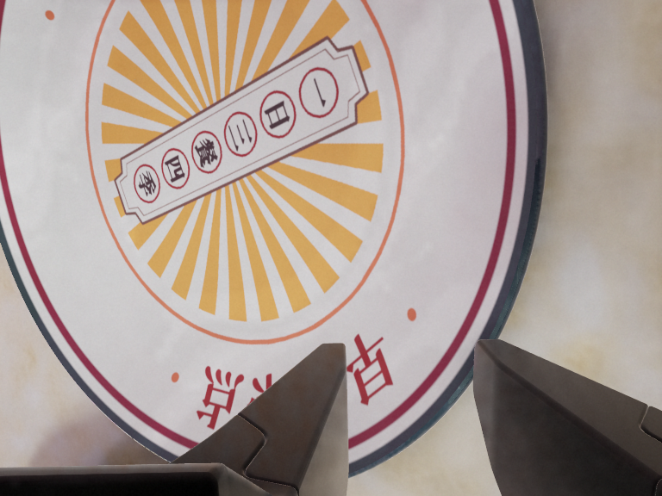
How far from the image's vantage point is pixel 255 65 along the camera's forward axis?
176 mm

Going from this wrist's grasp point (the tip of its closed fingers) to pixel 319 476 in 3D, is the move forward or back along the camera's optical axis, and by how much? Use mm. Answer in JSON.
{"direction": "back", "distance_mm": 41}

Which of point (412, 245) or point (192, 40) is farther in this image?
point (192, 40)

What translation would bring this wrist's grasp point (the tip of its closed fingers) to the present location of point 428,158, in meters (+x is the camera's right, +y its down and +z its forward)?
(0.010, -0.043, 0.040)

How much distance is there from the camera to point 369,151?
0.161 metres

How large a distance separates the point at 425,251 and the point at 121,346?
120mm

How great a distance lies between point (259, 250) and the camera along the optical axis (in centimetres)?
18.8

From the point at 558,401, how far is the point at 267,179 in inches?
4.82

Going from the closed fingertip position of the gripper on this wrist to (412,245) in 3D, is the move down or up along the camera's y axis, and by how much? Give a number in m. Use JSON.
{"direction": "up", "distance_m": 0.022}

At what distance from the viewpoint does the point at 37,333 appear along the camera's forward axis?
0.277 m

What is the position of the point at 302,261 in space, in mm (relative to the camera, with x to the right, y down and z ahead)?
(-8, 4, 180)

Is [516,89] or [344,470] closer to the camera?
[344,470]

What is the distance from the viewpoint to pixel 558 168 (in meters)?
0.144

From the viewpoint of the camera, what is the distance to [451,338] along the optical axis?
141 mm

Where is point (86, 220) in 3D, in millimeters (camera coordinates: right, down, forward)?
(-87, -10, 224)

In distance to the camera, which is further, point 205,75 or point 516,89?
point 205,75

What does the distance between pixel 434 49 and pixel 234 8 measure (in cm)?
6.7

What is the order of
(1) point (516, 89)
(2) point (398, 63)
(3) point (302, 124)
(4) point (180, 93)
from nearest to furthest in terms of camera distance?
(1) point (516, 89) → (2) point (398, 63) → (3) point (302, 124) → (4) point (180, 93)

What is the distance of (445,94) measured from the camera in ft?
0.461

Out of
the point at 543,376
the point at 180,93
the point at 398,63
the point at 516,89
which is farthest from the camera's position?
the point at 180,93

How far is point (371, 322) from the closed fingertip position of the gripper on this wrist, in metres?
0.056

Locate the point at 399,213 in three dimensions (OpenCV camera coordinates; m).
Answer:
(0.017, -0.009, 0.157)

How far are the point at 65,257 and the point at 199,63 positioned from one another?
9.0 cm

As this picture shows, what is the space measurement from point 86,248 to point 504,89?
161 millimetres

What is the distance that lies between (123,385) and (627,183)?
16.6 centimetres

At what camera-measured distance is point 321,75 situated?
165mm

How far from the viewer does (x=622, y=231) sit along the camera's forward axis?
139mm
